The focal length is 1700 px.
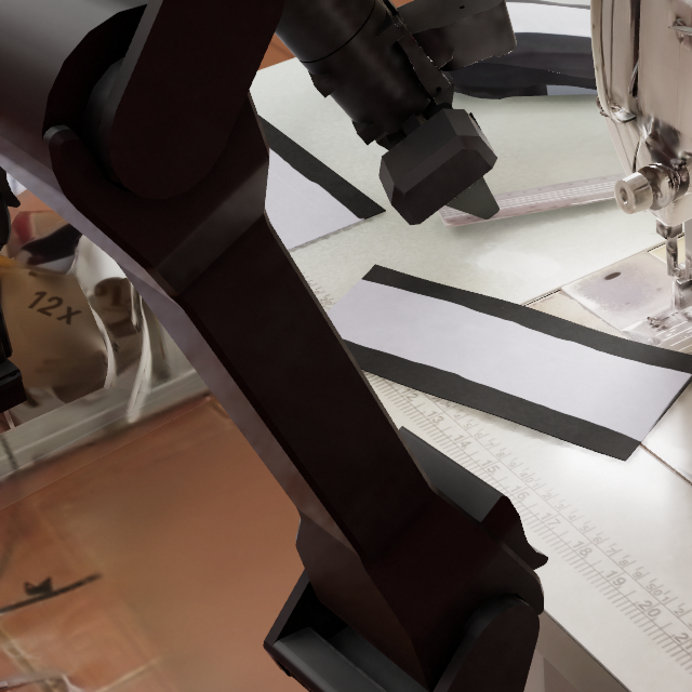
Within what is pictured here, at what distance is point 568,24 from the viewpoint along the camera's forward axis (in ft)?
3.857

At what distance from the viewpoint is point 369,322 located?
974mm

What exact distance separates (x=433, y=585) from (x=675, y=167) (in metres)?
0.333

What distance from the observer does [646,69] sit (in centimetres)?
82.7

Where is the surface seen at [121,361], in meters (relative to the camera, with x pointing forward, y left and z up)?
(2.106, 0.278, -0.019)

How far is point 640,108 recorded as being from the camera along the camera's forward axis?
2.771 ft

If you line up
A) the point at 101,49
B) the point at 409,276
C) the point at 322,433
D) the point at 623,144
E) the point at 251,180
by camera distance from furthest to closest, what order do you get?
1. the point at 409,276
2. the point at 623,144
3. the point at 322,433
4. the point at 251,180
5. the point at 101,49

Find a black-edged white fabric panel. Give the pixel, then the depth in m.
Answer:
(413, 335), 0.959 m

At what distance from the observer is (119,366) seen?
2.112 meters

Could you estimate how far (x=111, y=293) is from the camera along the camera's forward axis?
6.673 feet

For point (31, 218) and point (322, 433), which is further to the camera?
point (31, 218)

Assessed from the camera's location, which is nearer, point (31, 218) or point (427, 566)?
point (427, 566)

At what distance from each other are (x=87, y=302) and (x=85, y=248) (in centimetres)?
7.3

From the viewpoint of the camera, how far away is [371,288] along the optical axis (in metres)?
1.003

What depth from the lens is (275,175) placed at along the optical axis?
1.123 meters

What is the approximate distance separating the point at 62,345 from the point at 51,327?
2.8 centimetres

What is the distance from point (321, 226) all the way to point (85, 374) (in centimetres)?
112.7

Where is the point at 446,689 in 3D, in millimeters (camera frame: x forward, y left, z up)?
(588, -35, -119)
